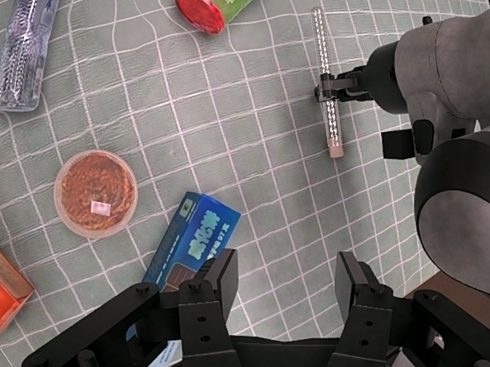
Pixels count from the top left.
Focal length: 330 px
From the wrist camera, does the long clear cylinder at (317, 33) show up left or right of the gripper?
A) left
B) right
B
The blue transparent bottle at (32, 38): nearer than 47cm to the end effector's fingertips?
A) Yes
B) No
A
Sideways distance, fingertips to point (159, 249)?
A) 14.8cm to the left
B) 14.8cm to the right
A
The gripper must shift which way to line up with point (111, 86), left or right?
A) right
B) left
B
How far above or below the gripper's pointing line does point (111, 86) sit in the in-hand camera?
A) 12.3cm up
B) 12.3cm down
A
Report the long clear cylinder at (317, 33)'s offset above or below the gripper's aim line in the gripper frame.
A) 19.7cm up
B) 19.7cm down
A
